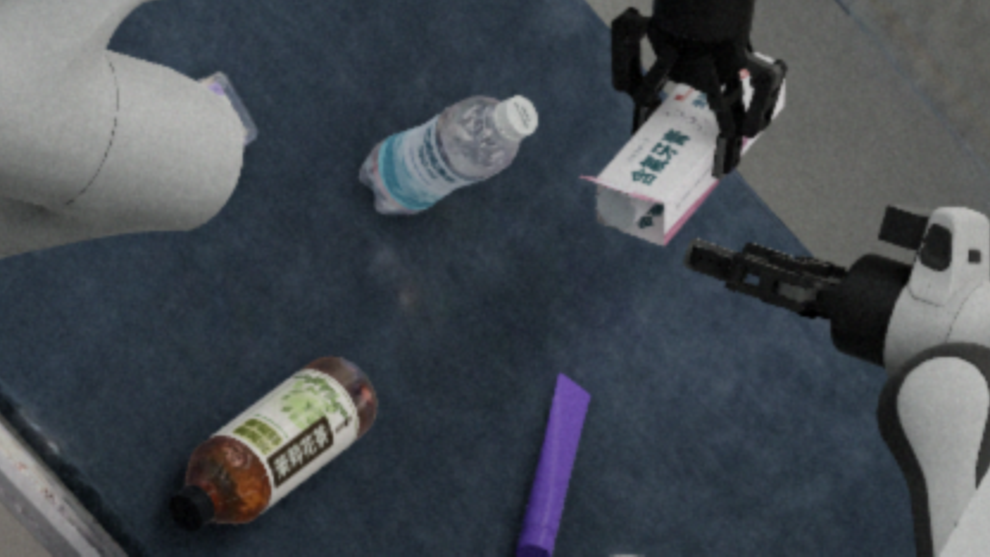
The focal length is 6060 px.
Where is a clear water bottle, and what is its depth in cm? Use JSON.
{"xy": [415, 172], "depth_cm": 456.7}
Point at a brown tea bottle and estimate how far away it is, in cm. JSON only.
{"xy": [320, 405], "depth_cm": 441.6}
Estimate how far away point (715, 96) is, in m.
4.470
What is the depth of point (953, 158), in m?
6.229
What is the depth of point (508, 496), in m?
4.604
